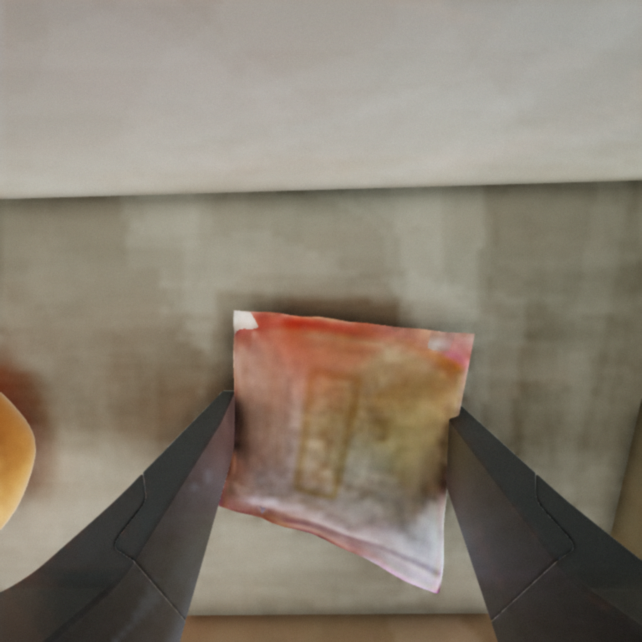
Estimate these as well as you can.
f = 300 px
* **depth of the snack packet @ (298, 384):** 0.088 meters.
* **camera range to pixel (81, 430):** 0.118 meters.
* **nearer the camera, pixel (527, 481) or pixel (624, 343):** Pixel (527, 481).
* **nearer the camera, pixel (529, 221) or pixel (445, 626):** Pixel (529, 221).
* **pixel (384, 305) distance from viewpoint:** 0.106 meters.
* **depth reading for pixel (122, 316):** 0.108 meters.
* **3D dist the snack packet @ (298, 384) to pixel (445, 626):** 0.136 meters.
